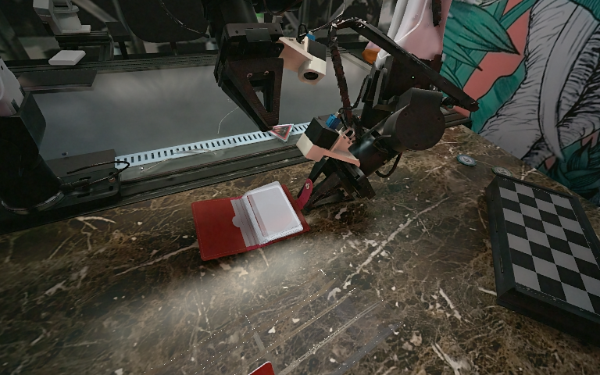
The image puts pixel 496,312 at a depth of 322 millimeters.
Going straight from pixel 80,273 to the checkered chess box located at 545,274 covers 575 millimeters.
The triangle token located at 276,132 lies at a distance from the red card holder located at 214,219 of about 260 millimeters.
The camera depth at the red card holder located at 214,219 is 375 millimeters.
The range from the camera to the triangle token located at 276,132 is 560 millimeters.
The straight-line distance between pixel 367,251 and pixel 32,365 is 382 millimeters.
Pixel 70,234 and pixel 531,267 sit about 608 millimeters from each other.
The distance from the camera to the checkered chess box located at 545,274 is 323 millimeters.
